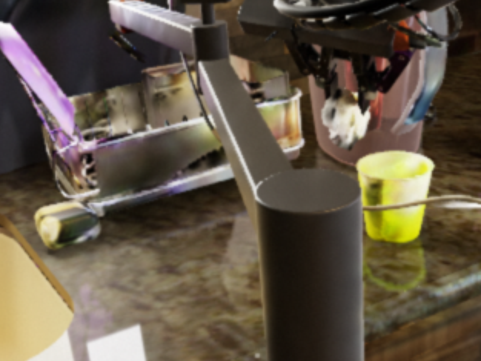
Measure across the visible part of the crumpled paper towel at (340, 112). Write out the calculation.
Real size ≈ 5.5 cm
Endpoints: (328, 100), (364, 135)
Size in the image = √((364 - 328)² + (135 - 100)²) = 50 px
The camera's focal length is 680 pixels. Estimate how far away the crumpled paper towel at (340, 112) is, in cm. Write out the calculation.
Depth = focal length × real size / size in the image = 680 × 5.5 / 50 = 74.8 cm
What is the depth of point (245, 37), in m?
1.203
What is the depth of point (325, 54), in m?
0.675
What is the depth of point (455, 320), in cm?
72.8
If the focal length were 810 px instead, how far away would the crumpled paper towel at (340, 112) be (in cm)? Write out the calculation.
Depth = focal length × real size / size in the image = 810 × 5.5 / 50 = 89.1 cm
